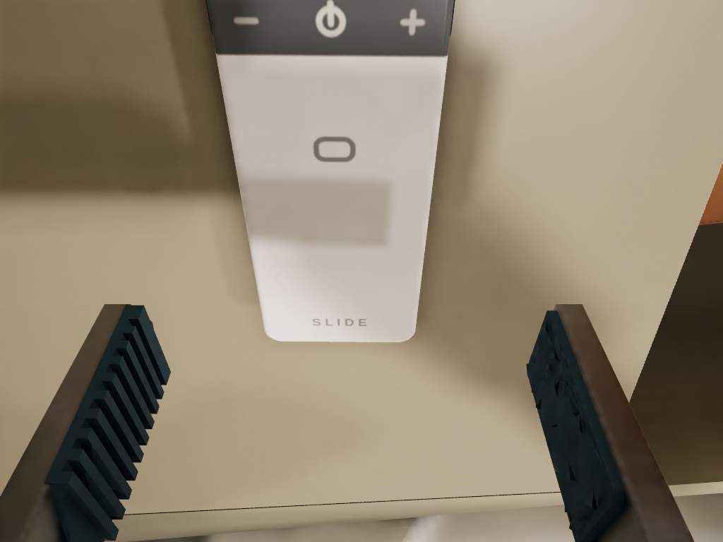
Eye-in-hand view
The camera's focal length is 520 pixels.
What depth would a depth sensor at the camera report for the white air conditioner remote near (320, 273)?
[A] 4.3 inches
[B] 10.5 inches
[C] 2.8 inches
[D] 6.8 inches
[D] 6.8 inches
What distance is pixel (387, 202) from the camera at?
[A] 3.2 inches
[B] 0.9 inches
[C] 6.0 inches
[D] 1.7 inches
[C] 6.0 inches
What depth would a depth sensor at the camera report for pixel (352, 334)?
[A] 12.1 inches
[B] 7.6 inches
[B] 7.6 inches
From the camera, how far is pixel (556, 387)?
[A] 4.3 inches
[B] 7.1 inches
[A] 4.3 inches
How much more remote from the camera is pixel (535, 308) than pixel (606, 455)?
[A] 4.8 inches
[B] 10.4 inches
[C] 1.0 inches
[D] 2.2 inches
[A] 4.8 inches
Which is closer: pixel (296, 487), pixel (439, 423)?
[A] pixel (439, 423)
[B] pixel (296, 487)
[A] pixel (439, 423)
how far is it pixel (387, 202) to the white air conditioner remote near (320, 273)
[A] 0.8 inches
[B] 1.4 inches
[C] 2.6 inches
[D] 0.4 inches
[B] 1.4 inches
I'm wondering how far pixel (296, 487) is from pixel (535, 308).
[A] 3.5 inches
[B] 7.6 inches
[B] 7.6 inches
